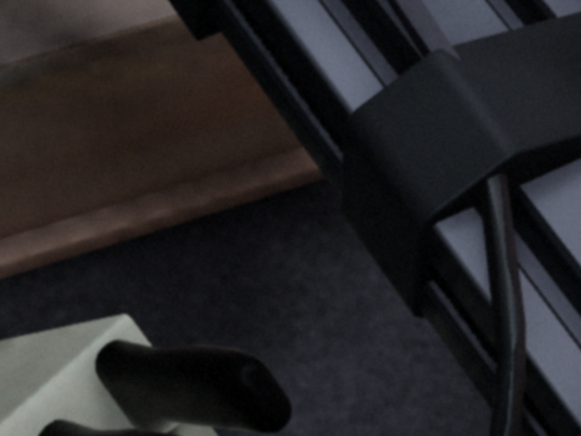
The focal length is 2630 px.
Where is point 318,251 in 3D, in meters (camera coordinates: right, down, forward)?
(0.008, 0.010, 0.763)

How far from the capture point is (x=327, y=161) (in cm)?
35.9

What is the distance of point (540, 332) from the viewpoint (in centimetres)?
32.4

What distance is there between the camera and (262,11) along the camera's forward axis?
1.175 ft

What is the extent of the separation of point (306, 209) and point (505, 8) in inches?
16.05

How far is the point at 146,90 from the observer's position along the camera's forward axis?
705 mm

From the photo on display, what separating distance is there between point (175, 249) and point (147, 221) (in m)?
0.013

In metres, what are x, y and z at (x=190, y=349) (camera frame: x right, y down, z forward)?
(-0.021, 0.027, 0.541)

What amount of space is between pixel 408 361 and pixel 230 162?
0.077 metres

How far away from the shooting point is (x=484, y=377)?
1.106 feet

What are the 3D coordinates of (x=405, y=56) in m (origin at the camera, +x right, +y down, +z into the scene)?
(0.016, -0.022, 0.356)

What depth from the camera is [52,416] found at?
0.568 meters

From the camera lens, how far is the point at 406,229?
0.338m

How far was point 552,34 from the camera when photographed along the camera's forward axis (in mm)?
348

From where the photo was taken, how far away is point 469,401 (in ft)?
2.439
